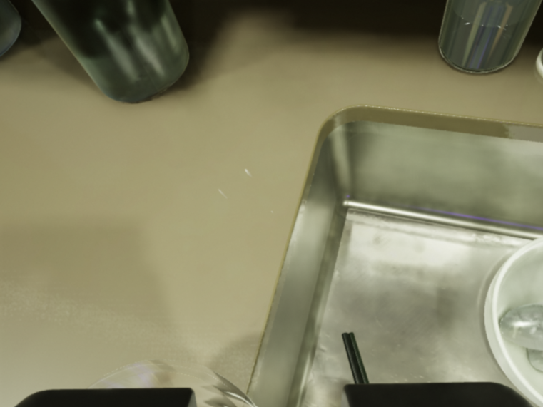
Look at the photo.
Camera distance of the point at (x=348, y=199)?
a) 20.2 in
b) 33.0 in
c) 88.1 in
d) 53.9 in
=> a
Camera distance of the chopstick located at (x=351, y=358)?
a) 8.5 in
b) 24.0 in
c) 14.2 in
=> c
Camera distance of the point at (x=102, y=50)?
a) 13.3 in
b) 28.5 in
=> a
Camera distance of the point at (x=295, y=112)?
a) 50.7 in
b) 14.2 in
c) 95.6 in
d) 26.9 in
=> b
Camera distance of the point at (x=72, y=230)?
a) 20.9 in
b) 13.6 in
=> b
